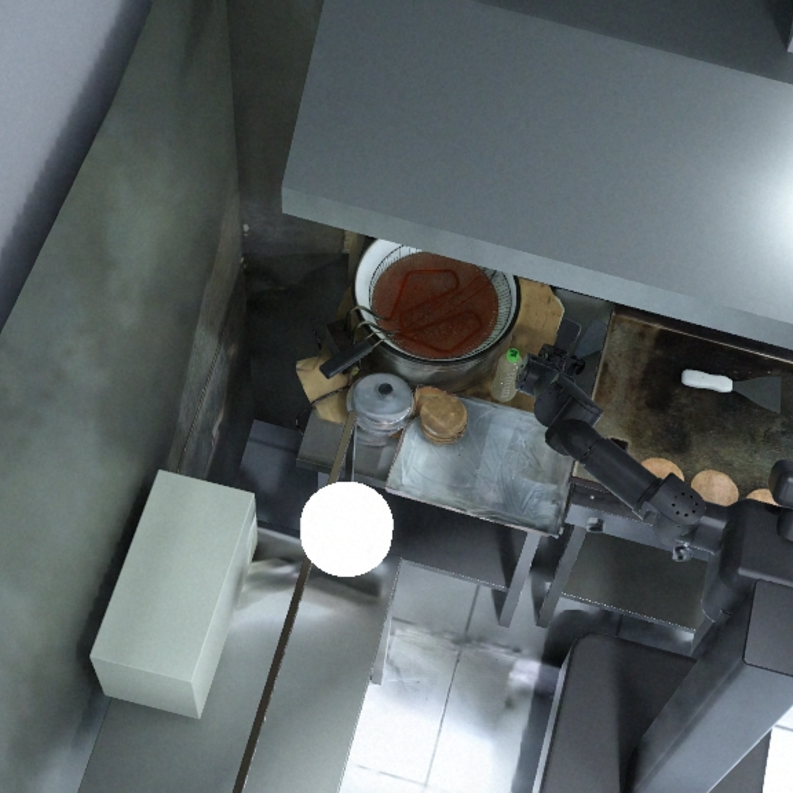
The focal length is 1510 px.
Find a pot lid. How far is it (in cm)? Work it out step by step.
Position in the image: (383, 409)
Endpoints: (351, 401), (414, 401)
Size in pixels = 414 - 351 = 63 px
Real size ≈ 15.4 cm
Distance from the camera = focal length × real size / size in pixels = 1510 × 15.4 / 63 = 369.1 cm
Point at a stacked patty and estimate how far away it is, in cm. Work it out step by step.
Position in the image: (439, 409)
Endpoints: (424, 425), (463, 405)
Size in pixels = √((463 - 424)² + (425 - 405)²) = 44 px
Real size ≈ 11.2 cm
Distance from the camera = focal length × real size / size in pixels = 1510 × 11.2 / 44 = 384.4 cm
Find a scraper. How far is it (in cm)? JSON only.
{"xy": [771, 401], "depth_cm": 368.8}
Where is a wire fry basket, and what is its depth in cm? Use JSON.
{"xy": [350, 353], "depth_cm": 361.0}
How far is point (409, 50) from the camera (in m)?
2.64
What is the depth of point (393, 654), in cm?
441.5
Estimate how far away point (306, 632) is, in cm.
347.5
